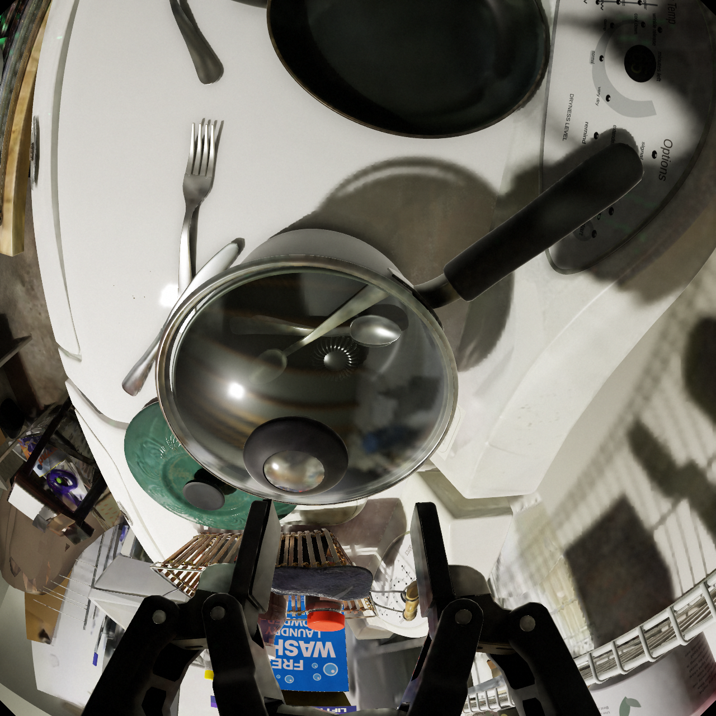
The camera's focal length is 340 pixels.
For the dark cloth at pixel (x=284, y=579) and the glass lid at pixel (x=328, y=359), which is farther from the camera?
the dark cloth
Along the viewing direction, how far away is the black saucepan at pixel (x=602, y=179), in cm?
12.6 centimetres
How far does the camera sit from the brown basket at pixel (x=210, y=537), in cm?
46.6 centimetres
Identify the one closer to the camera: the point at (x=44, y=288) or the point at (x=711, y=202).
the point at (x=711, y=202)
The brown basket at pixel (x=210, y=537) and the dark cloth at pixel (x=284, y=579): distance, in cm?
17.4 centimetres
How much is the distance from the glass lid at pixel (x=328, y=359) to the point at (x=409, y=662), in cm?
128.1 centimetres
Work out whether the point at (x=409, y=662) or the point at (x=205, y=66) is the more distant one.
the point at (x=409, y=662)
